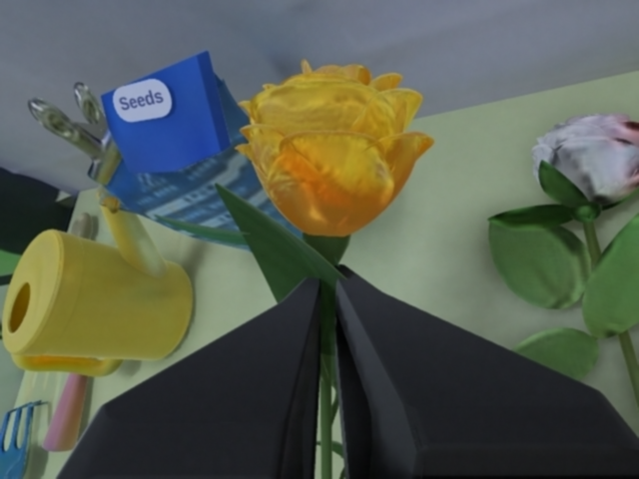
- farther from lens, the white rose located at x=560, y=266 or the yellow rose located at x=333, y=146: The white rose
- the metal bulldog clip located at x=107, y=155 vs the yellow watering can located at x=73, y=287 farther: The yellow watering can
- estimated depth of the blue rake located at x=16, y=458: 41.0 centimeters
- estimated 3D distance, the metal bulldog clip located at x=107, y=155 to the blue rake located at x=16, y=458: 42.5 centimeters
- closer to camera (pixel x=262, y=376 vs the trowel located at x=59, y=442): Pixel x=262, y=376
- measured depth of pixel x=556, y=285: 17.9 centimeters
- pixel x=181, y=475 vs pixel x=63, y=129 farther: Pixel x=63, y=129
